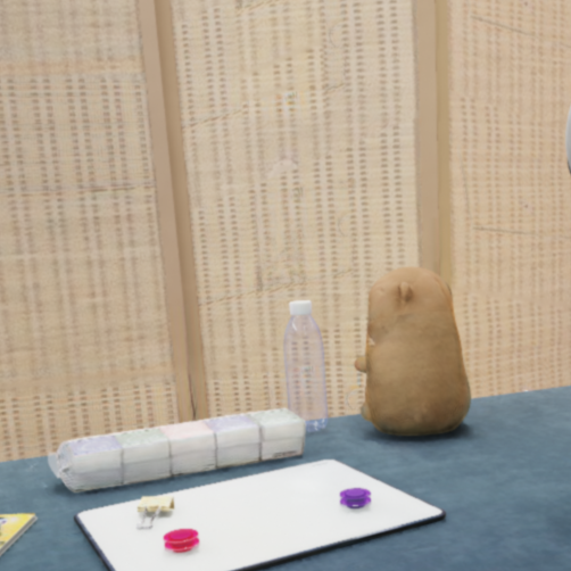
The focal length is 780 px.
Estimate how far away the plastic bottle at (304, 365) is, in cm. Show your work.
Actual span ~ 15.9 cm
Endpoints: (301, 315), (309, 432)
Span in pixels = sqrt((309 - 301)**2 + (432 - 315)**2) = 117 px
Distance = focal length * actual span / span in pixels = 780 * 15.9 / 117 = 106.0 cm
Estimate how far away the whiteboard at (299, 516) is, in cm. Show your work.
Actual span ~ 30.3 cm
Endpoints: (100, 559), (408, 493)
Span in pixels = sqrt((408 - 100)**2 + (559 - 493)**2) = 315 px
Distance = focal length * actual span / span in pixels = 780 * 30.3 / 315 = 75.0 cm
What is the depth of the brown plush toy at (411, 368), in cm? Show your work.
Actual span ~ 21.5 cm
Endpoints: (399, 268), (419, 435)
Span in pixels = sqrt((419 - 399)**2 + (435 - 268)**2) = 168 px
Distance = focal length * actual span / span in pixels = 780 * 21.5 / 168 = 99.8 cm
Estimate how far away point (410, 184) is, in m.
1.443
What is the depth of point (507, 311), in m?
1.590
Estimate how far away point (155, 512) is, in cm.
75.3
